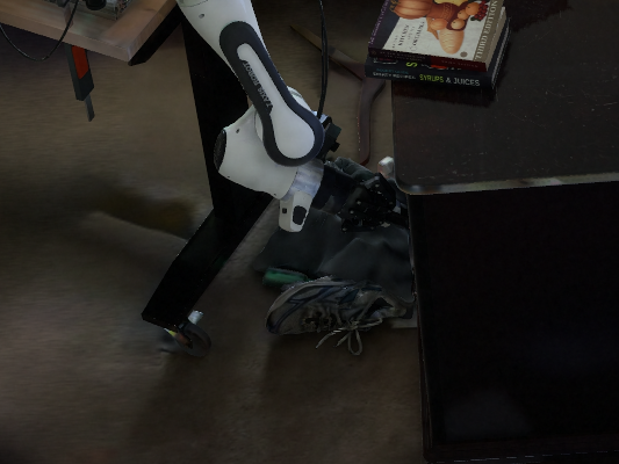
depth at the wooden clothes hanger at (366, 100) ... 535 cm
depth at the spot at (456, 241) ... 418 cm
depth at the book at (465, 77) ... 419 cm
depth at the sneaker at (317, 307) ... 487 cm
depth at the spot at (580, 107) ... 415 cm
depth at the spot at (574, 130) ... 411 cm
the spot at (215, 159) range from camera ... 425 cm
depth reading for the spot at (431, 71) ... 420 cm
